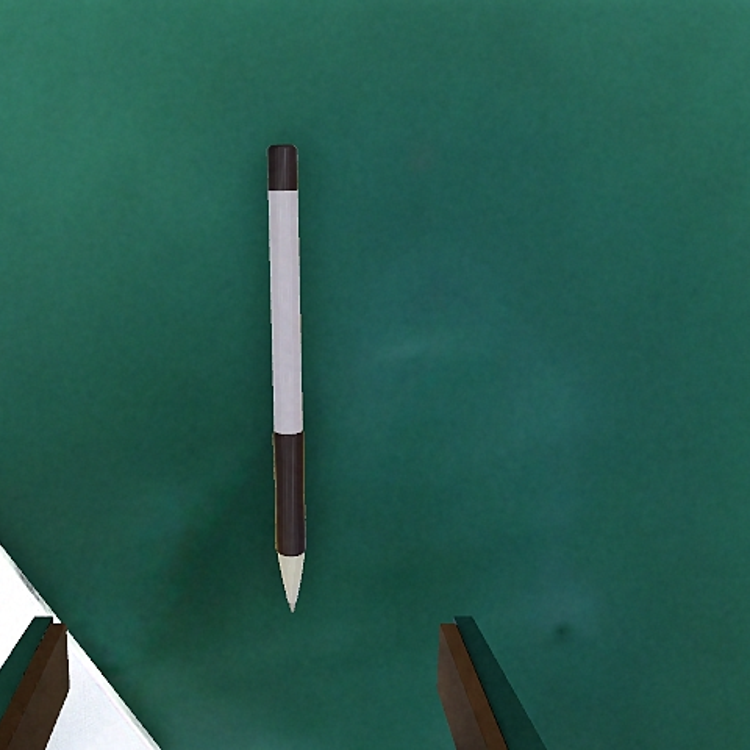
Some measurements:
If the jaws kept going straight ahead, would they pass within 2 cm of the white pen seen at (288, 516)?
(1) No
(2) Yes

(2)

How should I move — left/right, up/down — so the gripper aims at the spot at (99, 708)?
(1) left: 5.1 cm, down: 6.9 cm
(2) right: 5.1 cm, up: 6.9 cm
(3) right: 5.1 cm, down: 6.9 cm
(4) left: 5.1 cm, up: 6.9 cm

(1)

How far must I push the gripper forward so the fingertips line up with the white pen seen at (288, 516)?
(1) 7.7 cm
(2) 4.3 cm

(1)

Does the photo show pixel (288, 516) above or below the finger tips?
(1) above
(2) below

(1)

